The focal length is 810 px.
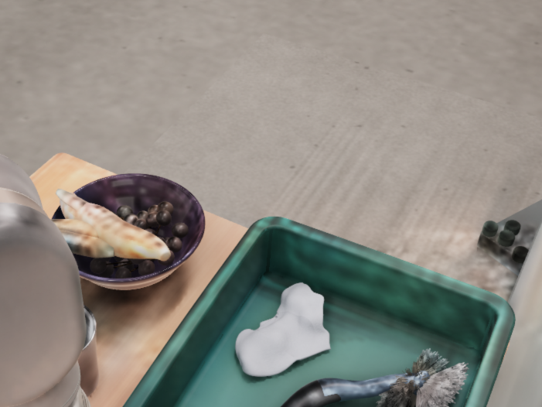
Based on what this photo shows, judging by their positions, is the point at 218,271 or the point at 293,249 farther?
the point at 293,249

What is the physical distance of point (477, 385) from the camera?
69.7 cm

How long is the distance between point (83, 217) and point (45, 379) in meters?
0.400

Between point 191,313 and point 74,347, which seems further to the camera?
point 191,313

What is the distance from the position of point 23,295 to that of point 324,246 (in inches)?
18.12

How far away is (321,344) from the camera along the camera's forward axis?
2.640 feet

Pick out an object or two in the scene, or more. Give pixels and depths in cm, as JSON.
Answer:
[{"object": "half peeled toy banana", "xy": [86, 237], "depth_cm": 80.2}, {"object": "crumpled cloth", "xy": [267, 347], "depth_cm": 78.6}, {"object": "long handled dish brush", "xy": [306, 401], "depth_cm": 73.5}]

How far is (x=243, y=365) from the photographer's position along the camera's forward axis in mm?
780

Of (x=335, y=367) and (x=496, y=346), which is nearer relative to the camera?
(x=496, y=346)

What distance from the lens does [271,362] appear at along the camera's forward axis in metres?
0.783

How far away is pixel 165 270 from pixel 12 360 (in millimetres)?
391

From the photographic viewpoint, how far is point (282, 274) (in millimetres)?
874

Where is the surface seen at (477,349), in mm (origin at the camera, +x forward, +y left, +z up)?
(809, -207, -146)

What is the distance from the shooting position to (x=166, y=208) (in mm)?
877

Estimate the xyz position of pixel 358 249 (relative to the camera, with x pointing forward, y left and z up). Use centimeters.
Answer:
(81.1, -8.8, -4.6)

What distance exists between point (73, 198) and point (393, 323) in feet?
1.171

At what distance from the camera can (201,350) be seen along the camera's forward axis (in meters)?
0.770

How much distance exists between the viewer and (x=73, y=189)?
0.976 meters
